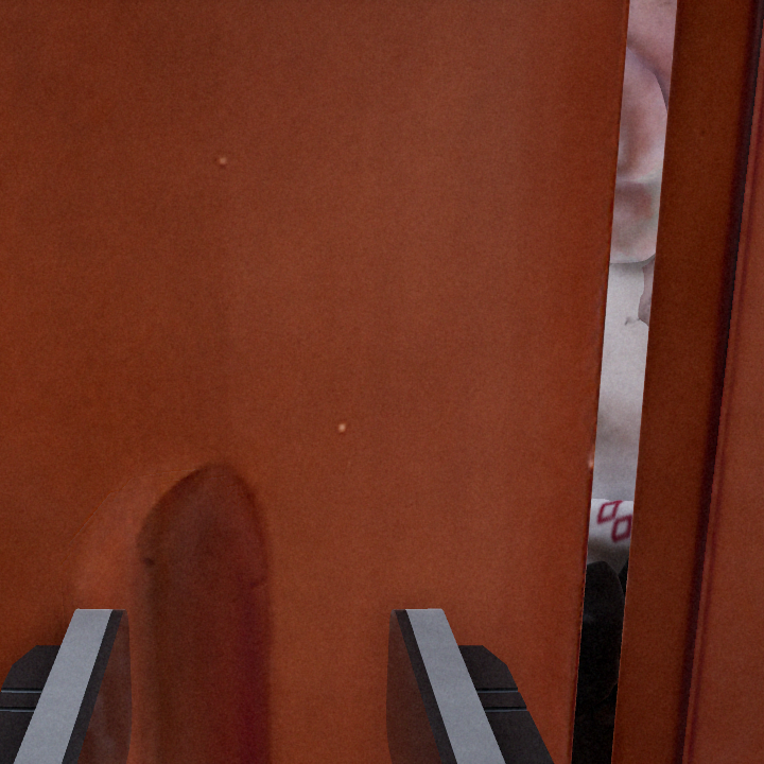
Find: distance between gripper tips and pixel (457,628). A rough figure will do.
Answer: ~2 inches
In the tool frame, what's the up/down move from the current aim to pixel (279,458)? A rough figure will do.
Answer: up 1 inch
